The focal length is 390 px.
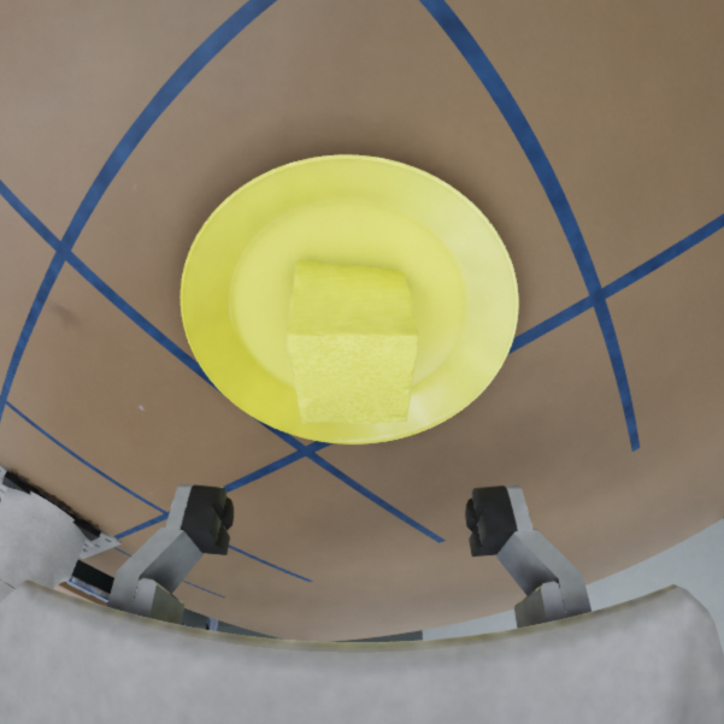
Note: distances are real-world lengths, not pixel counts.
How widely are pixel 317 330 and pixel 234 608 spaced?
802 millimetres

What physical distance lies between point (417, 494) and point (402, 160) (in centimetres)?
28.7

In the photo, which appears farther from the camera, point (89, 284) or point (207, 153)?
point (89, 284)

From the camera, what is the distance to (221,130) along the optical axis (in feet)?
0.510

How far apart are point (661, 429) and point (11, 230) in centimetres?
56.5

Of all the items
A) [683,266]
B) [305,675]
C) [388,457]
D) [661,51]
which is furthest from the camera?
[388,457]

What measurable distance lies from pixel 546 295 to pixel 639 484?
32.0 cm

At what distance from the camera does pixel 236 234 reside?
0.181m

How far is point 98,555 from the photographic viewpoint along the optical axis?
55.7 cm

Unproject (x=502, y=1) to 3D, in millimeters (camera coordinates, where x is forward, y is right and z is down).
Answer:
(113, 64, -162)

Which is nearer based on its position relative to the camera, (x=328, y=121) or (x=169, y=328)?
(x=328, y=121)

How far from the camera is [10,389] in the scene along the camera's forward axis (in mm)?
272

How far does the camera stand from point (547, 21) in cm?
11.5

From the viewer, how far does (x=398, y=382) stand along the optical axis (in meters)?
0.171

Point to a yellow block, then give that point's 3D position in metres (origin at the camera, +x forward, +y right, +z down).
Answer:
(371,349), at (0.158, 0.004, -0.005)

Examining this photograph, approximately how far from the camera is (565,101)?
14.1cm

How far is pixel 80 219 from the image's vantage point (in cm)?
17.8

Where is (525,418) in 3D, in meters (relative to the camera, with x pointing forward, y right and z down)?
(0.281, 0.127, 0.044)
